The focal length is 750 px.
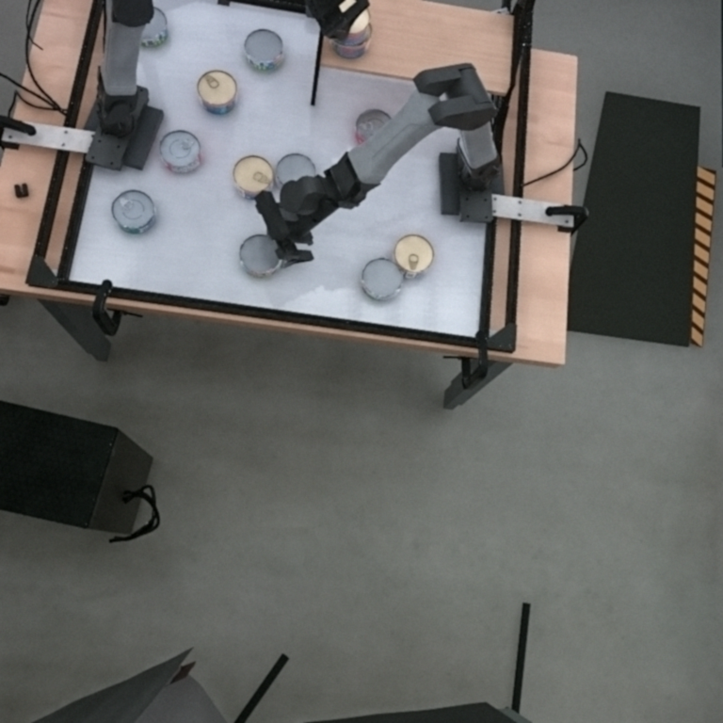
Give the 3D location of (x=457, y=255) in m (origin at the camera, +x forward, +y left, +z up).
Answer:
(1.604, -0.207, 0.228)

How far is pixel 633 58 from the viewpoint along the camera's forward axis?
2804 millimetres

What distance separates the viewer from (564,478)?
236.6cm

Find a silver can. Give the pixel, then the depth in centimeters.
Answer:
(387,282), 153.6 centimeters

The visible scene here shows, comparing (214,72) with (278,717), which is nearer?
(214,72)

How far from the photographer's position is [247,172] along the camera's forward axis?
1.553 meters

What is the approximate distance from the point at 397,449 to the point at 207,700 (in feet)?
2.907

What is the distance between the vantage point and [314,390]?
234.4cm

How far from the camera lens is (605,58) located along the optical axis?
2.790m

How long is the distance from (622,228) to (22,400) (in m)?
2.045

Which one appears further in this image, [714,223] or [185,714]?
[714,223]

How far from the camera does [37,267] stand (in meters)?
1.473

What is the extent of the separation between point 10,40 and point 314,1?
1.650 m

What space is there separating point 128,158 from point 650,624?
197.9 cm

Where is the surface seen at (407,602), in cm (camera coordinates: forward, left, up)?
(221.5, -13.5, -71.7)

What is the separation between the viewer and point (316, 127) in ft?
5.395

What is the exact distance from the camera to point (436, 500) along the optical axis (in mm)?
2301

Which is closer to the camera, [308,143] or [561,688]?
[308,143]
